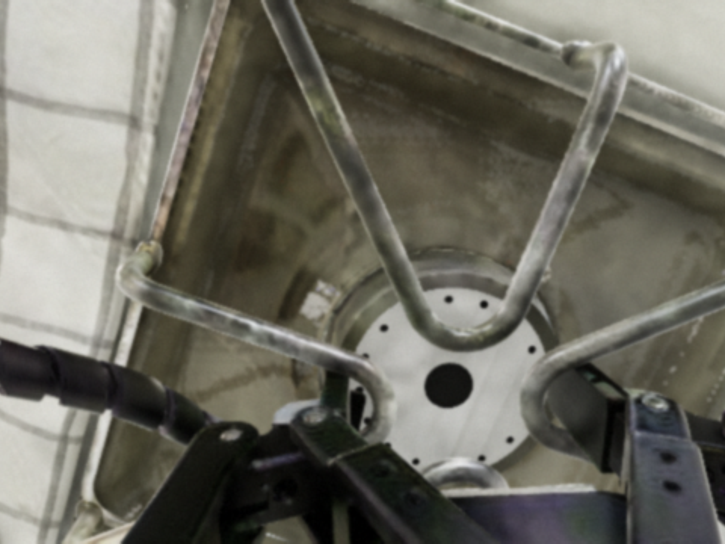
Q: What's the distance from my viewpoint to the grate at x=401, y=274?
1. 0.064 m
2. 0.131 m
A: 2
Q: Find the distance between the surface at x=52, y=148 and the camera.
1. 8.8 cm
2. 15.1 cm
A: 2
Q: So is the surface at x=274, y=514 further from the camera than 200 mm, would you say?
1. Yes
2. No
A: 2
